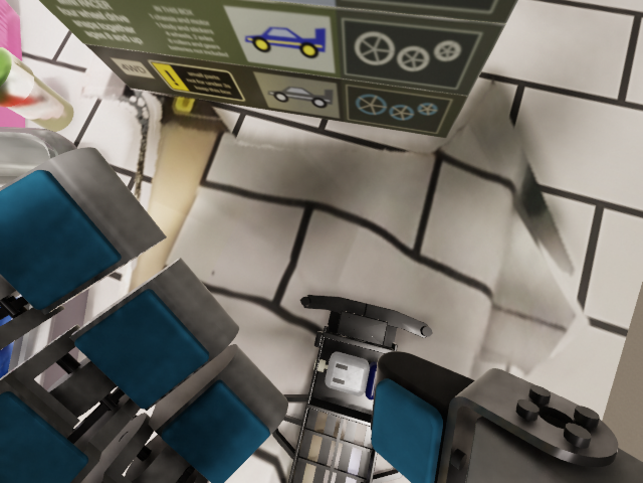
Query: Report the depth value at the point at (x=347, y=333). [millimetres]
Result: 168
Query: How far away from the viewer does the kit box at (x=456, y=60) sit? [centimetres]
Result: 13.7
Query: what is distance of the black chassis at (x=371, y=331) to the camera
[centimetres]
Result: 16.7
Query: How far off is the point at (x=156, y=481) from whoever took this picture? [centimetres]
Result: 8.2
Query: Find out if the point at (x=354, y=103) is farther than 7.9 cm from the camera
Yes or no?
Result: yes
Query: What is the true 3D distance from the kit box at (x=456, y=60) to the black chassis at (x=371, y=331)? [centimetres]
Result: 13.6
